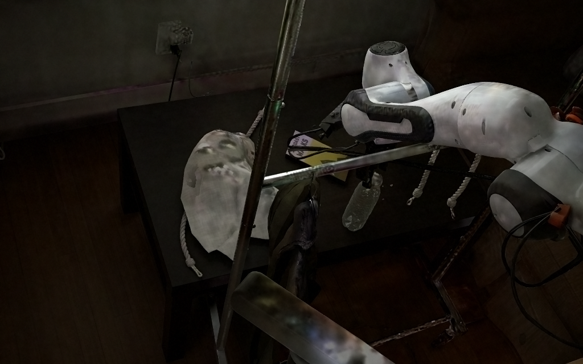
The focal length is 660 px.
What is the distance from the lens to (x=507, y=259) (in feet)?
6.498

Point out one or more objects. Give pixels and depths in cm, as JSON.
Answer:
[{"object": "white rope", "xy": [451, 204], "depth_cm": 150.0}, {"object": "clear water bottle", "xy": [356, 210], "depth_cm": 158.9}, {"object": "clothes rack", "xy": [258, 174], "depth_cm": 115.1}]

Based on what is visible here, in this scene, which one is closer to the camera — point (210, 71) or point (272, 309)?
point (272, 309)

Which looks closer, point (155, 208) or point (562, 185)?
point (562, 185)

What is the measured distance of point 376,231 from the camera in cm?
168.2

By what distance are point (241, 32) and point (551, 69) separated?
1047 millimetres

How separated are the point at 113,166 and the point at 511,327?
1.379 metres

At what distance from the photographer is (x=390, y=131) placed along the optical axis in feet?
3.691

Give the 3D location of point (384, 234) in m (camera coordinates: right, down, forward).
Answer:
(0.237, 0.133, 1.682)

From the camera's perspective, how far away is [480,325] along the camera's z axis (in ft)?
6.882

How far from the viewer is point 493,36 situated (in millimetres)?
2100

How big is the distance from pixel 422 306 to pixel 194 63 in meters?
1.117

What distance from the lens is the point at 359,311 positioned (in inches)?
80.62

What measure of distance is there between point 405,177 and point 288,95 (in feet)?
1.353

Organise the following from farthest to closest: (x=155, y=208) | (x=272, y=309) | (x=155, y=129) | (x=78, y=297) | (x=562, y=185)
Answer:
(x=78, y=297) > (x=155, y=129) > (x=155, y=208) > (x=562, y=185) > (x=272, y=309)

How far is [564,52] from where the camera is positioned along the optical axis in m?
2.270

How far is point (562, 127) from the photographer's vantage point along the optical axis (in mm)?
931

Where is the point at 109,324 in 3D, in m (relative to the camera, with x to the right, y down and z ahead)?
(-0.520, 0.407, 1.881)
